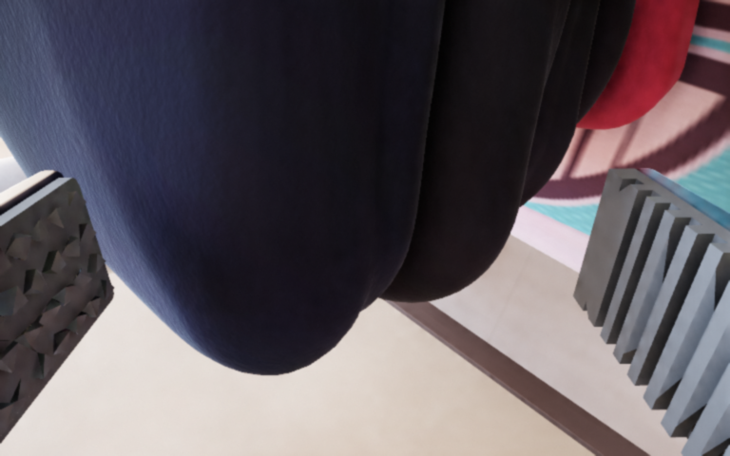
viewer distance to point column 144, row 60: 6.0 centimetres
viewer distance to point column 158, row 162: 6.5 centimetres
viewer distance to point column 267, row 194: 6.2 centimetres
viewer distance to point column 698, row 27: 16.9 centimetres
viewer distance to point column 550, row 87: 11.0 centimetres
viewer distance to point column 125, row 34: 6.1 centimetres
